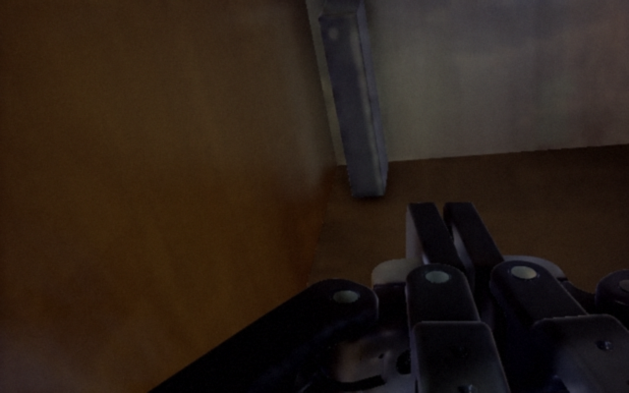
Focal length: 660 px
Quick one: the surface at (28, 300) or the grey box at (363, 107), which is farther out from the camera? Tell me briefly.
The grey box at (363, 107), I'd say.
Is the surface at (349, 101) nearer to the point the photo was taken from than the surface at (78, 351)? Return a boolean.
False
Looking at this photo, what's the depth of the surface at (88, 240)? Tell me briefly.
Looks like 17.1 centimetres.
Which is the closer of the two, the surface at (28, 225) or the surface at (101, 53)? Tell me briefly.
That's the surface at (28, 225).
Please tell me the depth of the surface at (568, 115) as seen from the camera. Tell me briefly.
The surface at (568, 115) sits about 43.1 centimetres away.
